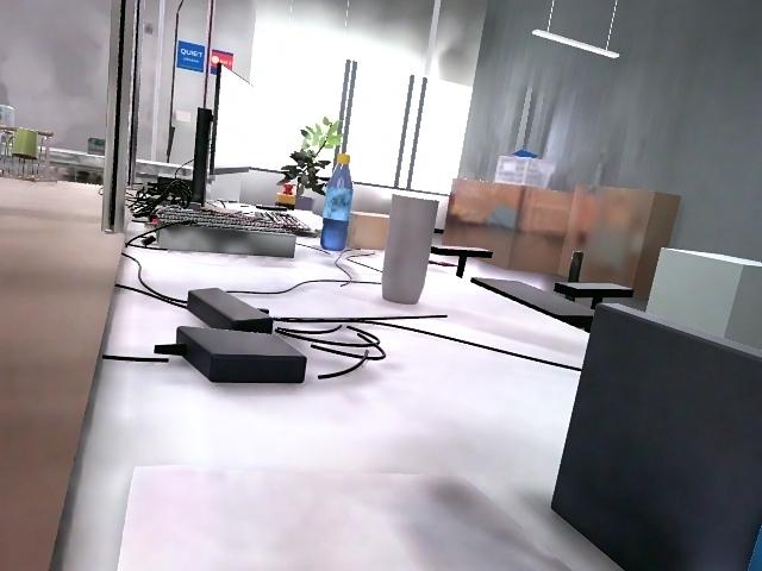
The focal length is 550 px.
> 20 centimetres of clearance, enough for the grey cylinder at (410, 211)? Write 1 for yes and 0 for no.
1
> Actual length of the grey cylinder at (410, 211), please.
17 centimetres
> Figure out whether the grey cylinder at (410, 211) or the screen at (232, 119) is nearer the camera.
the grey cylinder
